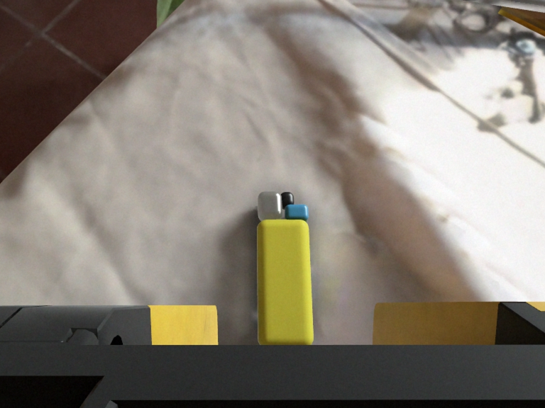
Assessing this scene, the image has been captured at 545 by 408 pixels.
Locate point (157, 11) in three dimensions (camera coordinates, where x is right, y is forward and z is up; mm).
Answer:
(-157, 592, 263)

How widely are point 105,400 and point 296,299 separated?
5.37 inches

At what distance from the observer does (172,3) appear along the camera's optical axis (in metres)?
0.588

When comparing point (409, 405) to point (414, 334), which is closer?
point (409, 405)

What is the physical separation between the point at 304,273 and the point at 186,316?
0.291ft

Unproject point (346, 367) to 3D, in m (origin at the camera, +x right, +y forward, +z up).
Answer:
(0.006, 0.035, -0.013)

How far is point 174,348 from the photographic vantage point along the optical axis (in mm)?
39

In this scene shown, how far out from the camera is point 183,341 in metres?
0.080

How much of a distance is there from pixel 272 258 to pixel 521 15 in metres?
0.171

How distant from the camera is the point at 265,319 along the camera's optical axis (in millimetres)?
162

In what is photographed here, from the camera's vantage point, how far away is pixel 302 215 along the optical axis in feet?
0.573

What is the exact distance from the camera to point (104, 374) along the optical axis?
34 millimetres

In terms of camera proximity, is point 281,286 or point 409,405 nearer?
point 409,405

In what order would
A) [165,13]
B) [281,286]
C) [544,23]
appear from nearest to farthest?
[281,286] < [544,23] < [165,13]

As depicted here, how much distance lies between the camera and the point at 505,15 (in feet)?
0.704

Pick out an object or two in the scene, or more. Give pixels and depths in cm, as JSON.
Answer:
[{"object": "yellow lighter", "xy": [286, 263], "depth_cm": 16.8}]

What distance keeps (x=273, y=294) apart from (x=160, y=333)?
0.331 feet

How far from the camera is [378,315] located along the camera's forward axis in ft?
0.384
